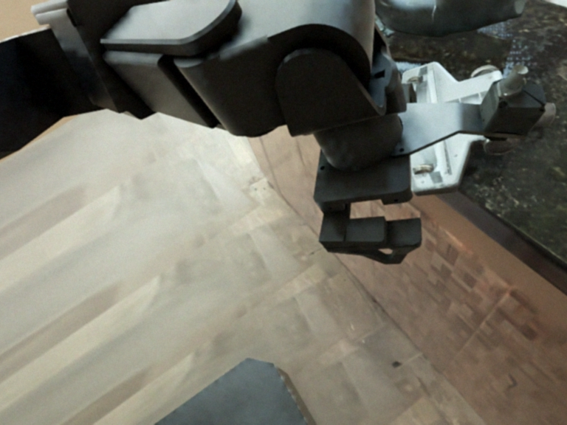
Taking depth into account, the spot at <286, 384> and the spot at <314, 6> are 110.1 cm apart.
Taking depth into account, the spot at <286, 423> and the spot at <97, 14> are 105.5 cm apart.
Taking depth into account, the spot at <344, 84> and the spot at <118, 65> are 19.0 cm apart.
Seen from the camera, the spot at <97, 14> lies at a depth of 27.0 cm.
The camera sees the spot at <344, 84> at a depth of 17.4 cm.
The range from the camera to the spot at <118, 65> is 26.6 cm.
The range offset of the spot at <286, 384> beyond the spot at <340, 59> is 90.5 cm.
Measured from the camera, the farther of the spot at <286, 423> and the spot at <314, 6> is the spot at <286, 423>.
